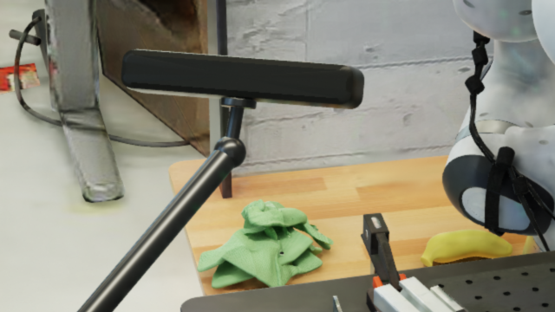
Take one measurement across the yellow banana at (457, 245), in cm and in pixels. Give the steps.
Physical size ≈ 8.6 cm
Edges: (424, 250), (505, 240)
Apparent size = sqrt((505 - 424)^2 + (250 - 240)^2) = 82 px
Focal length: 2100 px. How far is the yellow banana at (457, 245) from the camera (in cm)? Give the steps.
Distance = focal length * physical size / apparent size = 2100 * 8.6 / 82 = 220.2 cm
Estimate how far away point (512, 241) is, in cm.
220.0
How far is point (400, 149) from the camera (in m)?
2.344
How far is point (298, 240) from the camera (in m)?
2.142
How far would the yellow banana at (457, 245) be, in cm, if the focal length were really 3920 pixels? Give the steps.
Distance = focal length * physical size / apparent size = 3920 * 8.6 / 82 = 411.1 cm
